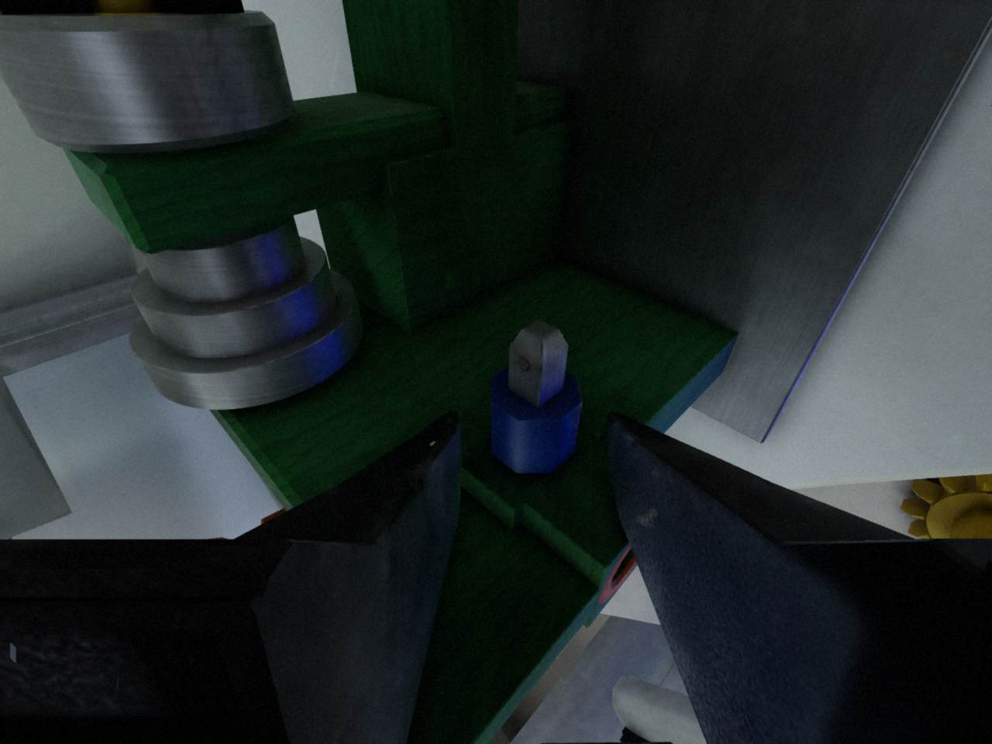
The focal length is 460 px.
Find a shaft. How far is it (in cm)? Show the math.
Pixel: (540, 421)
Edge pixels: (491, 396), (581, 396)
Size in the image = 581 - 491 = 90 px
Real size: about 2.0 cm
Depth = focal length * real size / size in the image = 460 * 2.0 / 90 = 10.2 cm
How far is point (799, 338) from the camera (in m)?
0.145
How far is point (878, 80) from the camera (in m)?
0.107
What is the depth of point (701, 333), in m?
0.157
